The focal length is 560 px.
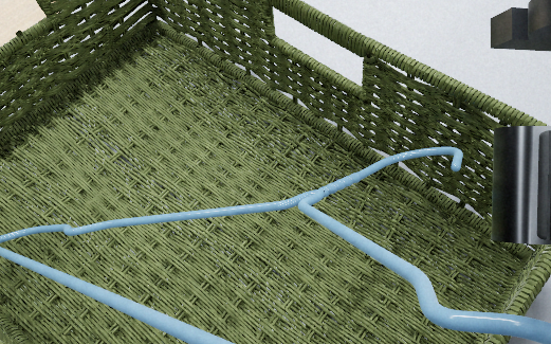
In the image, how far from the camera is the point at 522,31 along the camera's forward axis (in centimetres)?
5.8

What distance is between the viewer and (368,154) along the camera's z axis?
414 millimetres

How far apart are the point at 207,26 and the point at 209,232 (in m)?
0.169

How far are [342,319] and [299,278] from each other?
1.53 inches

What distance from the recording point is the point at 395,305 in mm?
354

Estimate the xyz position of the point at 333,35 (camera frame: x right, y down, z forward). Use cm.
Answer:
(3.6, -8.3, 34.1)

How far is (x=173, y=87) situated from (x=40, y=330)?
0.211 metres

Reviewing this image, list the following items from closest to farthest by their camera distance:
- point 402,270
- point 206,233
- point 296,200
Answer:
point 402,270 < point 296,200 < point 206,233

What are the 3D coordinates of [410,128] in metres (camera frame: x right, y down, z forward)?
(0.088, -0.028, 0.356)

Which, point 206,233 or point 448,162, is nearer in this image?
point 448,162

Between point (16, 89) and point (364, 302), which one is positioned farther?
point (16, 89)

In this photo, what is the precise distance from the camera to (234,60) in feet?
1.523

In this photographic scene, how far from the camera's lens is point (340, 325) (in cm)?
34.8

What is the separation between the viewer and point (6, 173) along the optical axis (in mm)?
434

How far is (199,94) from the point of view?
466 millimetres

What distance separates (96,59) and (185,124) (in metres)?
0.103

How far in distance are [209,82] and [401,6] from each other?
19.2 centimetres

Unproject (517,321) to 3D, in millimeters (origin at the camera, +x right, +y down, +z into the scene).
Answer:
(51, 31, 113)

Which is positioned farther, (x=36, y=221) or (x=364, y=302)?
(x=36, y=221)

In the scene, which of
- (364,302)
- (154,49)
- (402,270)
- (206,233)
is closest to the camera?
(402,270)

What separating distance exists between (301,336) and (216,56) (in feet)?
0.816

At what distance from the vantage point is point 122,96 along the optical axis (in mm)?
469

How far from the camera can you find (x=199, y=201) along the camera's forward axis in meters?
0.405
